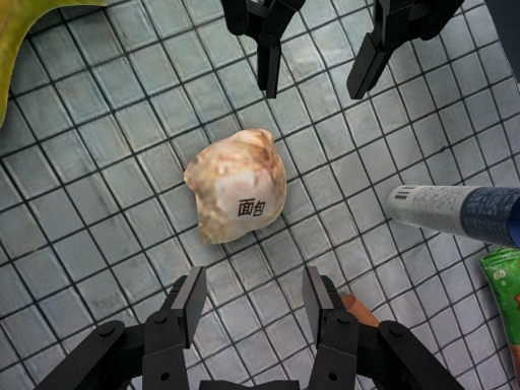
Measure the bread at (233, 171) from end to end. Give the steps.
Physical span ≈ 9.8 cm
Edge pixels: (225, 139), (249, 231)
Span in the image = √((249 − 225)² + (231 − 139)²) = 95 px
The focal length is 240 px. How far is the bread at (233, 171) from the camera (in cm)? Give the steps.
Distance from the camera = focal length × physical span ÷ span in the image = 240 × 9.8 ÷ 95 = 24.8 cm
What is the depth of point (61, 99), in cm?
24.3
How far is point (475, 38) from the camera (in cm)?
29.9
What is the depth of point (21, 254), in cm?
24.5
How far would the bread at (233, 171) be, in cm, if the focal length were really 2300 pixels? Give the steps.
Distance from the camera = focal length × physical span ÷ span in the image = 2300 × 9.8 ÷ 95 = 237.3 cm
